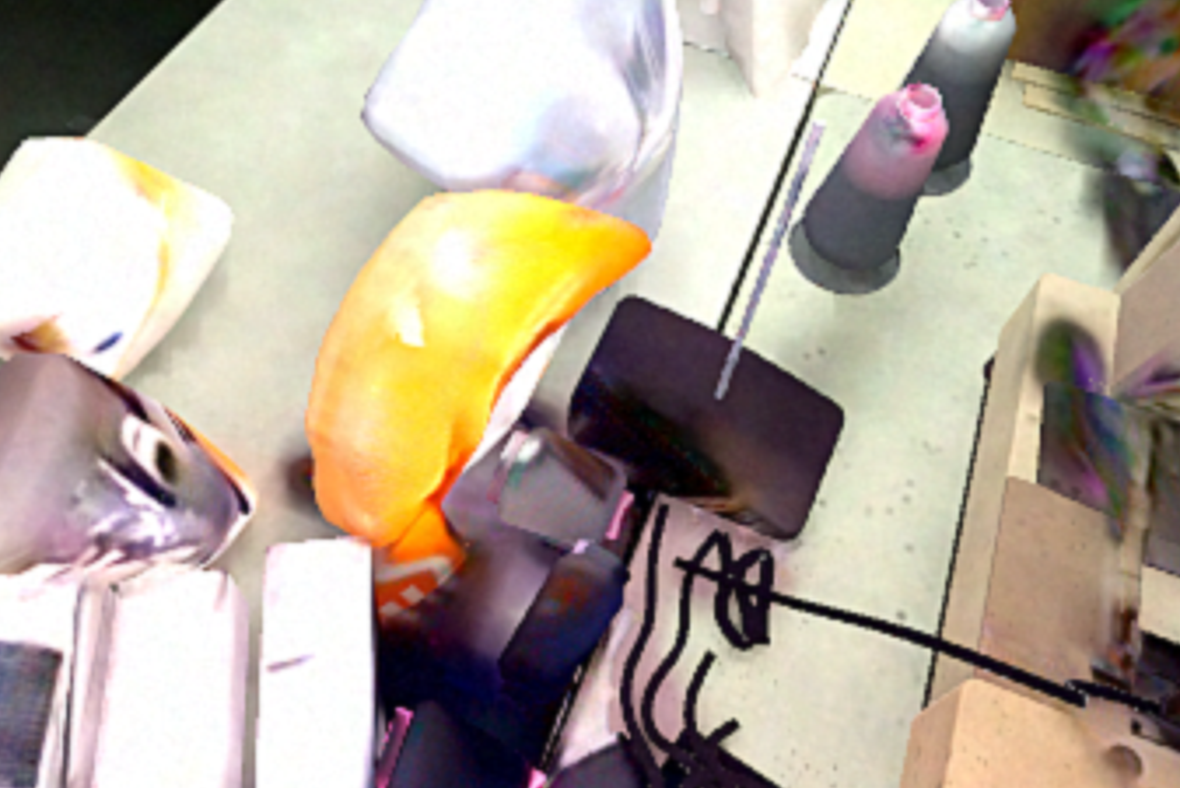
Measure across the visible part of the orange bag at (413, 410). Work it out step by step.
Real size ≈ 27.8 cm
Edge pixels: (342, 528), (544, 196)
Size in the image = sqrt((544 - 342)^2 + (528 - 196)^2) = 389 px
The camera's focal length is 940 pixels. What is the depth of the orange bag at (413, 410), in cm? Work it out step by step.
Distance from the camera = focal length * real size / size in the image = 940 * 27.8 / 389 = 67.2 cm
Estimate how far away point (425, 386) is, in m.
0.616
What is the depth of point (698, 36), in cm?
114.3
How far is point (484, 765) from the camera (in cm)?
61.0
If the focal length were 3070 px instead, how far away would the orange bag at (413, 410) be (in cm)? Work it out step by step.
Distance from the camera = focal length * real size / size in the image = 3070 * 27.8 / 389 = 219.4 cm
